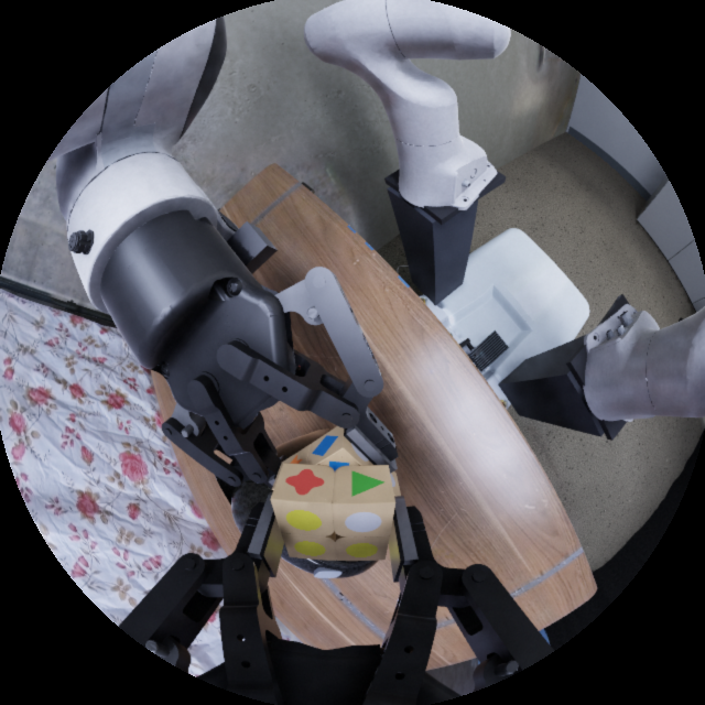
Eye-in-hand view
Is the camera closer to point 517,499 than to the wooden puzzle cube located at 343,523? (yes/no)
no

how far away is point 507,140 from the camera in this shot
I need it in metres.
0.962 metres

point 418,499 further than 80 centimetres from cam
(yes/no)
no

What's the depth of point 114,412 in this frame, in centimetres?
43.7 centimetres

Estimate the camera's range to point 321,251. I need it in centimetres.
47.2 centimetres

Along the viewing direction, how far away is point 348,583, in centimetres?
34.5 centimetres

